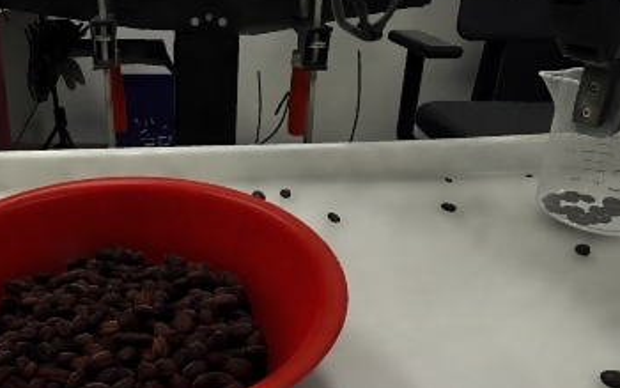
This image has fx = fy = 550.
Q: Is the gap between the camera and the surface at x=217, y=43 smaller than 0.29 meters? Return a boolean.
A: false
Q: Depth difference? the surface at x=418, y=119 vs. the surface at x=314, y=252.
A: Estimated 1.308 meters.
Q: So how far away from us is the surface at x=227, y=371 in this picture?
A: Approximately 0.193 meters.
Q: Of the surface at x=298, y=229 and the surface at x=461, y=124, which one is farther from the camera?
A: It's the surface at x=461, y=124.
Q: What's the depth to the surface at x=275, y=179?
A: About 0.412 meters.
Q: What is the Euclidean distance between the surface at x=275, y=179 and the surface at x=418, y=119?
A: I'd say 1.165 meters.
